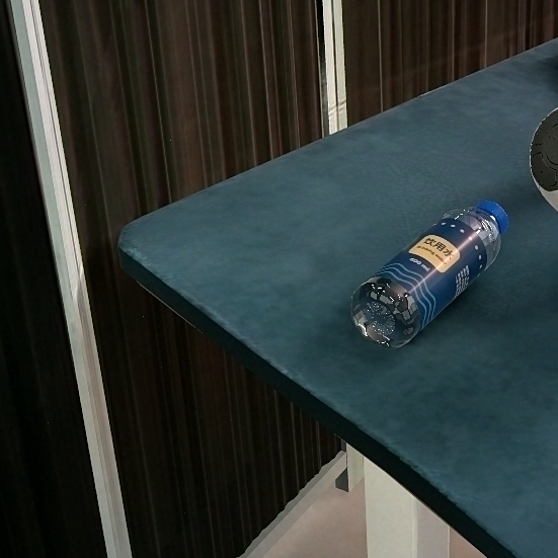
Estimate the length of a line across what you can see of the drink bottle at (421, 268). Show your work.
Real span ≈ 6.8 cm
Endpoints: (403, 249), (451, 301)
Span in the image = √((451 − 403)² + (301 − 249)²) = 71 px
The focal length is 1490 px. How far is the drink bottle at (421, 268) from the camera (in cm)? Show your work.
Distance = focal length × real span / span in the image = 1490 × 6.8 / 71 = 142.7 cm
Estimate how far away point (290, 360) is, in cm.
139.8
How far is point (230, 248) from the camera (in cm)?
156.0
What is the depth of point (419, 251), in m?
1.41
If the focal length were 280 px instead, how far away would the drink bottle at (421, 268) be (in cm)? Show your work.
Distance = focal length × real span / span in the image = 280 × 6.8 / 71 = 26.8 cm
